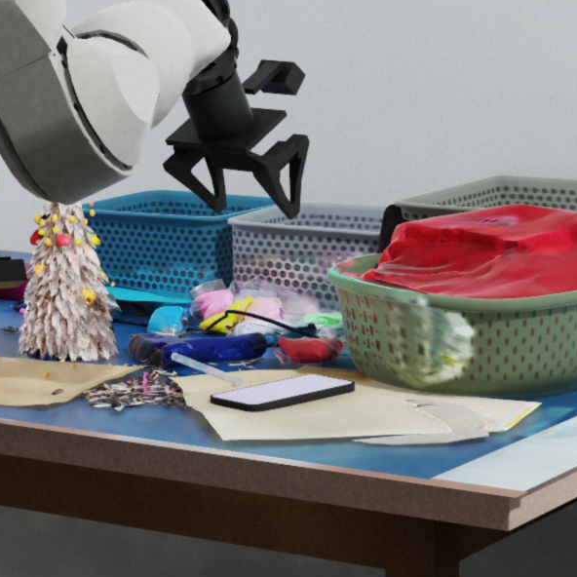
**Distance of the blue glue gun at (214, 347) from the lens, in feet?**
8.7 ft

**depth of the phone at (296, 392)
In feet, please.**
8.0 ft

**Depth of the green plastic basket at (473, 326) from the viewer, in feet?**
8.0 ft

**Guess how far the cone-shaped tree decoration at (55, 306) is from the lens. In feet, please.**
8.8 ft

